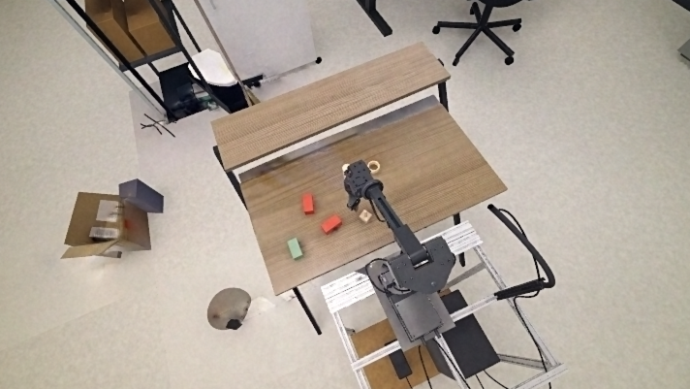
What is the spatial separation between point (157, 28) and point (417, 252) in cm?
191.0

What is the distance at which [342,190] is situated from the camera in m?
0.989

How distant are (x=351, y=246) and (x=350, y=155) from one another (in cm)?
33.1

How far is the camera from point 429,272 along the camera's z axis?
1.547 feet

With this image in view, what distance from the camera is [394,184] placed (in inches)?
38.78

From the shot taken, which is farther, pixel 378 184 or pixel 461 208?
pixel 461 208

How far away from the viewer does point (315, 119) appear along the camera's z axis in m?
0.955

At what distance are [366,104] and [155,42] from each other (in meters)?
1.465

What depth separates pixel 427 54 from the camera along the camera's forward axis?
1.044 metres

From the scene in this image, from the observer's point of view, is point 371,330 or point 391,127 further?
point 371,330

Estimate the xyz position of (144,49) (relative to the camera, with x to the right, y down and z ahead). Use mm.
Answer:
(-1150, -830, 1677)

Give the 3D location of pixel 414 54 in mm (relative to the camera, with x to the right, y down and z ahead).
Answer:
(244, -494, 1049)

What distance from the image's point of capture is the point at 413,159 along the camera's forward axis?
1022 millimetres

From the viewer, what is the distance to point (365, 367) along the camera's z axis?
1.237 m

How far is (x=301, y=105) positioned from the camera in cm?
98.5

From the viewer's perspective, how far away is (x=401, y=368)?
119.6 cm

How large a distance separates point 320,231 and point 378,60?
0.634m

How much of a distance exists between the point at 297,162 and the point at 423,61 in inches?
22.06

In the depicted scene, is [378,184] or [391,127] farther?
[391,127]

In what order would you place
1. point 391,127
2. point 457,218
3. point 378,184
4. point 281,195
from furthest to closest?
point 457,218, point 391,127, point 281,195, point 378,184

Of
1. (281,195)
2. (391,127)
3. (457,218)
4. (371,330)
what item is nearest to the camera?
(281,195)

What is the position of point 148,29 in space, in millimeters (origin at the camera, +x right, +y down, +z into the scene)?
(-1077, -904, 1603)

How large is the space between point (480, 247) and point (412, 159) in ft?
1.171
